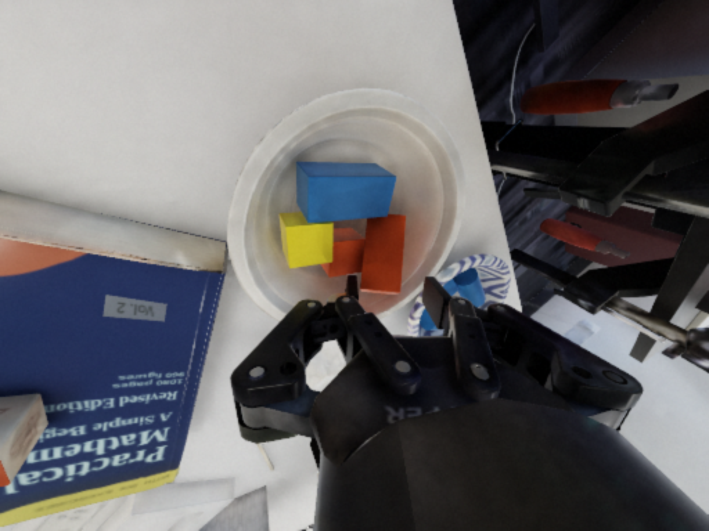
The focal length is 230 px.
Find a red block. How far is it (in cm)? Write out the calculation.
Pixel: (381, 252)
Opposite edges: (380, 293), (385, 217)
Span in the image = sqrt((385 - 380)**2 + (293 - 217)**2) = 76 px
Physical span ~ 5.8 cm
Depth = focal length * physical span / span in the image = 230 * 5.8 / 76 = 17.6 cm
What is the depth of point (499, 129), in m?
0.365
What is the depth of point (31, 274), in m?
0.103
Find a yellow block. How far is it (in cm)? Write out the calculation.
Pixel: (302, 242)
Opposite edges: (282, 241), (332, 236)
Span in the image = sqrt((332 - 282)**2 + (241 - 236)**2) = 50 px
Physical span ~ 3.2 cm
Depth = focal length * physical span / span in the image = 230 * 3.2 / 50 = 14.7 cm
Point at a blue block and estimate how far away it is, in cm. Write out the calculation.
Pixel: (348, 195)
Opposite edges: (296, 192), (392, 192)
Span in the image = 392 - 296 = 96 px
Physical span ~ 6.5 cm
Depth = focal length * physical span / span in the image = 230 * 6.5 / 96 = 15.6 cm
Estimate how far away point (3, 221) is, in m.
0.101
